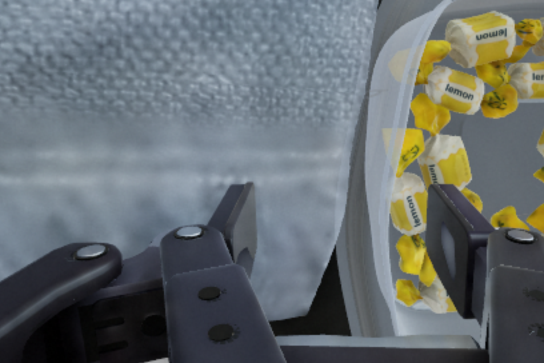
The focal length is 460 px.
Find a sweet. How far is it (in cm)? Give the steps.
Pixel: (440, 88)
Opposite edges: (460, 113), (471, 74)
Span in pixels = √((471 - 460)² + (113 - 74)²) = 41 px
Physical span ≈ 1.5 cm
Distance from the camera = focal length × physical span / span in pixels = 460 × 1.5 / 41 = 16.8 cm
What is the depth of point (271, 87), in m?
0.161
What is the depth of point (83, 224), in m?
0.156
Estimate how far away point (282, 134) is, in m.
0.167
